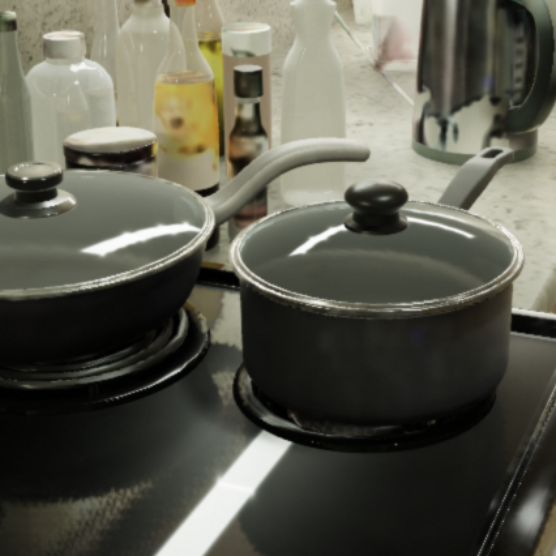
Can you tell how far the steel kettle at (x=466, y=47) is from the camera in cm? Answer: The steel kettle at (x=466, y=47) appears at a camera distance of 144.1 centimeters.
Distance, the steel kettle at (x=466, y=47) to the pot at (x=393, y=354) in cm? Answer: The direct distance between the steel kettle at (x=466, y=47) and the pot at (x=393, y=354) works out to 73.6 centimeters.
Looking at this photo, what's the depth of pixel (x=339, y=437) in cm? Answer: The range from the camera to pixel (x=339, y=437) is 82.4 centimeters.
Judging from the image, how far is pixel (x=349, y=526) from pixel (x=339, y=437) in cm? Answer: Pixel (x=349, y=526) and pixel (x=339, y=437) are 9.1 centimeters apart.
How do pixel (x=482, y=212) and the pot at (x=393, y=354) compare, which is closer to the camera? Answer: Comparing pixel (x=482, y=212) with the pot at (x=393, y=354), the nearer to the camera is the pot at (x=393, y=354).
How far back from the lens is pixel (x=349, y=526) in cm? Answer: The z-distance from the camera to pixel (x=349, y=526) is 74.3 centimeters.
